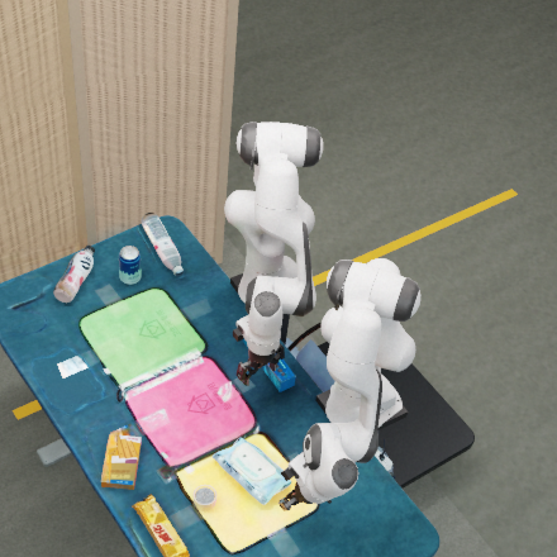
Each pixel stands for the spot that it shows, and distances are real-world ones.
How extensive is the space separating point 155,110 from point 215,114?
0.779 ft

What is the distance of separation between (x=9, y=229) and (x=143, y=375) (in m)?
0.91

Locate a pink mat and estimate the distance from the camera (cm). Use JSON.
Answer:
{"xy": [200, 420], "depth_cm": 297.3}

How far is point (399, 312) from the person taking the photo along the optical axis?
2418 mm

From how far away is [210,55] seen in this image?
11.603ft

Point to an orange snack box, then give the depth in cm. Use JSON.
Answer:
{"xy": [114, 470], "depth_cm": 281.8}

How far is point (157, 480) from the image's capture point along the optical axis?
2.84m

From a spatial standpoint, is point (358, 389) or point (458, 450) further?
point (458, 450)

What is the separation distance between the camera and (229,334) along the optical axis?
318.8 cm

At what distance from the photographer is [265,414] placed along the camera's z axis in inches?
118.46

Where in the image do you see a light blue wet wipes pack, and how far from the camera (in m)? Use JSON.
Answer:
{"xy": [265, 477], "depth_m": 2.803}

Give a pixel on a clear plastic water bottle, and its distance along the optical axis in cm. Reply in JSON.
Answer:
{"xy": [171, 262], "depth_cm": 329.7}

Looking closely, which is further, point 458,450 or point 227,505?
point 458,450

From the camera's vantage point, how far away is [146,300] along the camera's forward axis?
324.4 cm

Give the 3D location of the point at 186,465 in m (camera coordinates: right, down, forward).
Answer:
(-0.250, 0.507, 2.873)

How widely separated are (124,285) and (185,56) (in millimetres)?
785

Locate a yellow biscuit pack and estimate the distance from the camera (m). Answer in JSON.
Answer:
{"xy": [165, 533], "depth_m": 2.692}

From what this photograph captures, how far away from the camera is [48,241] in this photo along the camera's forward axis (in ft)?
12.46

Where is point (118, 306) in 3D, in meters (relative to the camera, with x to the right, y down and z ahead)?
(-0.483, 0.086, 3.218)

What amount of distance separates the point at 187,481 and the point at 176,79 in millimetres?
1393

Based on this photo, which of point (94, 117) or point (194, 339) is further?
point (94, 117)

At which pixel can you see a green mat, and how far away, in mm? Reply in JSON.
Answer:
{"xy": [142, 356], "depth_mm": 3104}

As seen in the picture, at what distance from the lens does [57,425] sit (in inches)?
115.19
